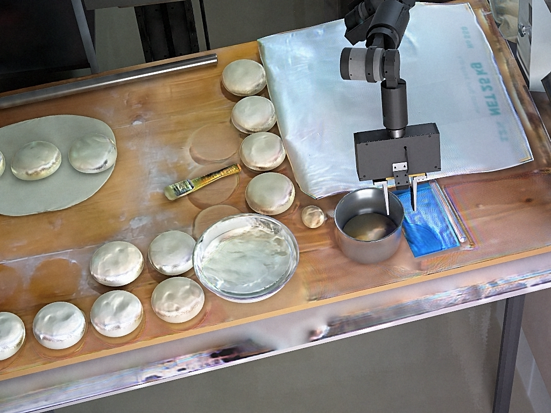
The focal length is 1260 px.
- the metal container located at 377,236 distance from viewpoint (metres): 2.49
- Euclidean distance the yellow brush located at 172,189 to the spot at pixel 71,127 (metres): 0.30
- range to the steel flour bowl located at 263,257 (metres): 2.47
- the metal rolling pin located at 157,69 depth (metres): 2.82
